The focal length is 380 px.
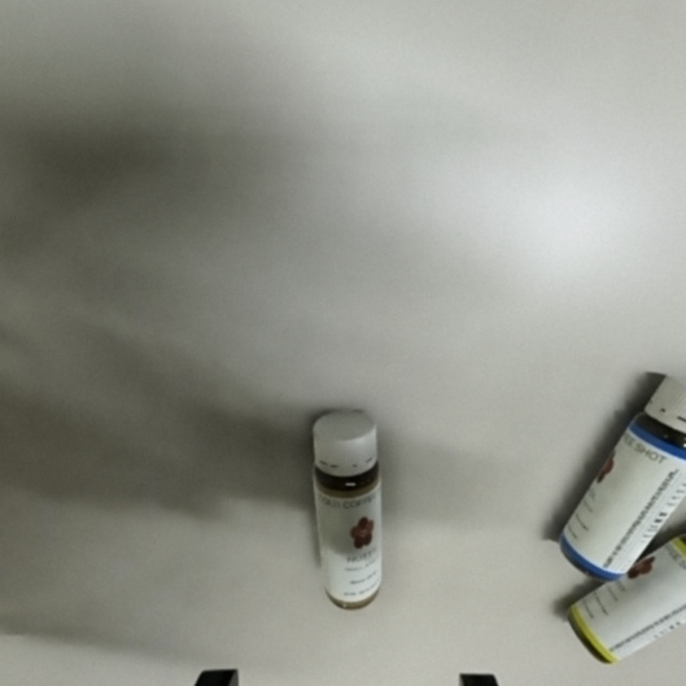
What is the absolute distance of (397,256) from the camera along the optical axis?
0.400 ft

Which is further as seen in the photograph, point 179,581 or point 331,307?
point 179,581

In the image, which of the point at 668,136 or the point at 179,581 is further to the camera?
the point at 179,581

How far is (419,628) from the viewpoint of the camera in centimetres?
16.7

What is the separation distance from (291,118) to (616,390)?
139mm

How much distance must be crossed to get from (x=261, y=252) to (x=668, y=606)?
7.96 inches

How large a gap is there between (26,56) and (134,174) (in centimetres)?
3.5

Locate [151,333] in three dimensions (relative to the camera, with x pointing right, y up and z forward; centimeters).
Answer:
(-6.5, 0.1, 13.3)

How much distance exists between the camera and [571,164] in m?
0.11

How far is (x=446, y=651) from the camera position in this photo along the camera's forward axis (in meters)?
0.17

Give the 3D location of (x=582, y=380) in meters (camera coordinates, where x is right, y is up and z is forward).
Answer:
(0.086, -0.015, 0.130)

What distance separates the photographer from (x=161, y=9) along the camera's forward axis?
110mm

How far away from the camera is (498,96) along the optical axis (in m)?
0.11

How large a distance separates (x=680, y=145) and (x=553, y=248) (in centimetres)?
4.1

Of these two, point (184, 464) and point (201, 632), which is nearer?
point (184, 464)

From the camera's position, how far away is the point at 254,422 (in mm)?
140

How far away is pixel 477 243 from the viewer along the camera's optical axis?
12.0 centimetres

